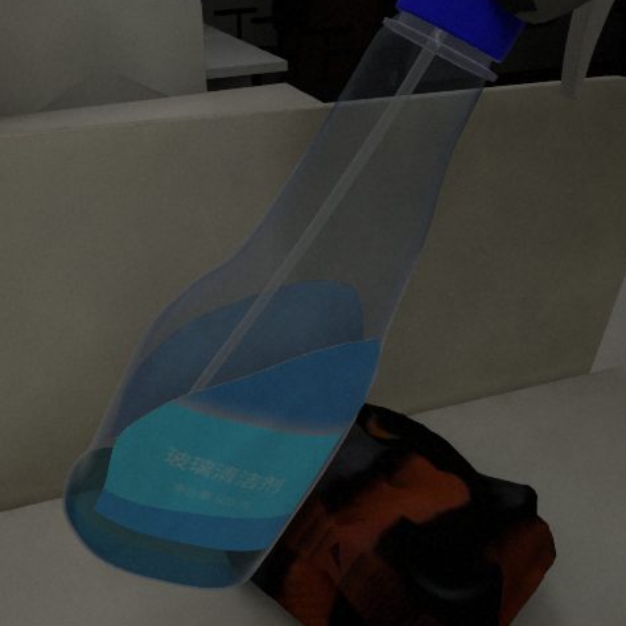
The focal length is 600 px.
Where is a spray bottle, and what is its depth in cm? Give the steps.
Location: (300, 326)
Edge pixels: (137, 577), (441, 30)
Size in pixels = sqrt((441 - 137)^2 + (577 - 30)^2) = 626 px
True size ≈ 20.7 cm
Depth = focal length * true size / size in pixels = 600 * 20.7 / 626 = 19.8 cm
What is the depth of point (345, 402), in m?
0.198
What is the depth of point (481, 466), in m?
0.376
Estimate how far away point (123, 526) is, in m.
0.220
